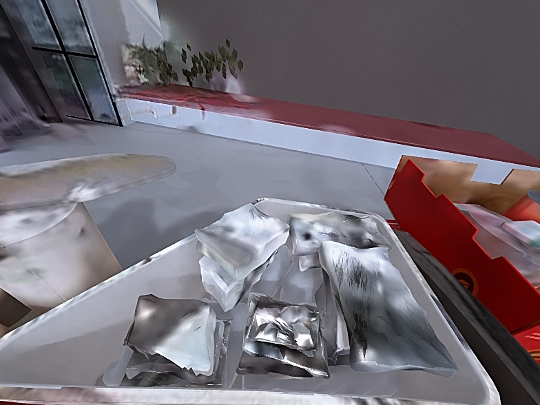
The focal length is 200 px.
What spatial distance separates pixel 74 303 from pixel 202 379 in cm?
8.1

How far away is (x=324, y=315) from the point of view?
0.149 metres

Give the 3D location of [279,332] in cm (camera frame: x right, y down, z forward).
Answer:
(0.3, 7.3, 11.0)

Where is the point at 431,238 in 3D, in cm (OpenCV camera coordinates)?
(21.3, 5.2, 28.8)

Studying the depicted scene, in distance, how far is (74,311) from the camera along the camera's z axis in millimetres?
103

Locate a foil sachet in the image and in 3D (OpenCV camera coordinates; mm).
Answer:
(272, 322), at (0, 69, 112)

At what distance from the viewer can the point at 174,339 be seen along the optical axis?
0.095 meters

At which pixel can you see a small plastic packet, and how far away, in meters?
[255, 229], 0.147 meters

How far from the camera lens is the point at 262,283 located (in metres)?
0.176

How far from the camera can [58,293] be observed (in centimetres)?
18.8

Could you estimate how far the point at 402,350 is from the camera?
102 millimetres

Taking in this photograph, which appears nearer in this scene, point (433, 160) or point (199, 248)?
point (199, 248)

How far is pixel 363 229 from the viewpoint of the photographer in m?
0.181

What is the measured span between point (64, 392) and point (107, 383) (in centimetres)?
6.3

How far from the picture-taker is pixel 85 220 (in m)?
0.198

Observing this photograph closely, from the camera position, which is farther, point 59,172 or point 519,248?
point 519,248

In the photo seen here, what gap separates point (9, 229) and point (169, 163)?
0.150m

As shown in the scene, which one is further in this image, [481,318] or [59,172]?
[59,172]

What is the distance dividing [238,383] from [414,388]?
0.419ft
